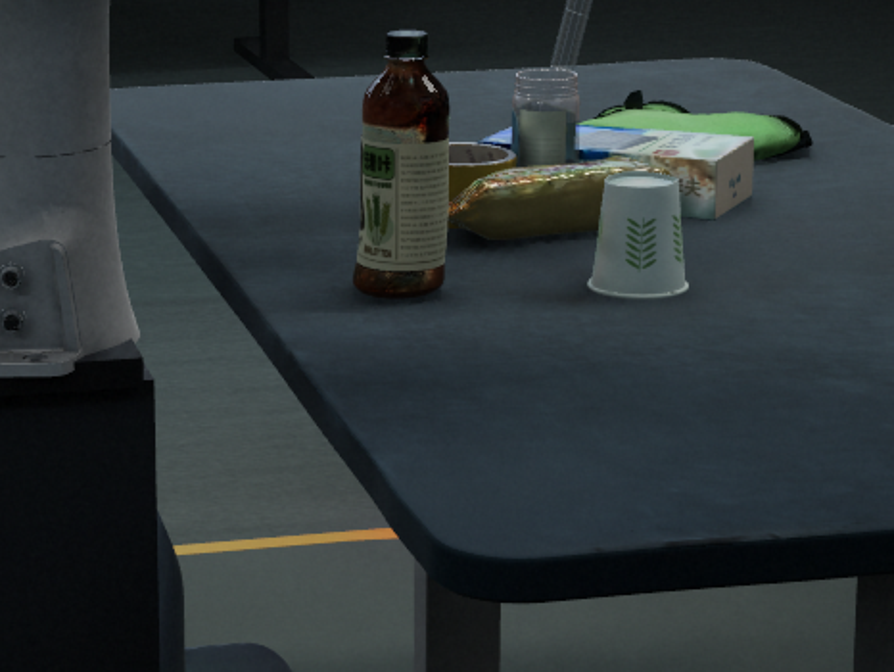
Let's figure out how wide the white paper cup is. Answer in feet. Approximately 0.2 ft.
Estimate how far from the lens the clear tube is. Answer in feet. The clear tube sits about 7.7 ft away.
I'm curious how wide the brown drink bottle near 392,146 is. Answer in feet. Just about 0.2 ft.
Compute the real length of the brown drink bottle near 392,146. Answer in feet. 0.6 ft.
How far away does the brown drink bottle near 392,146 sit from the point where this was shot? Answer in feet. Depth: 6.8 ft.
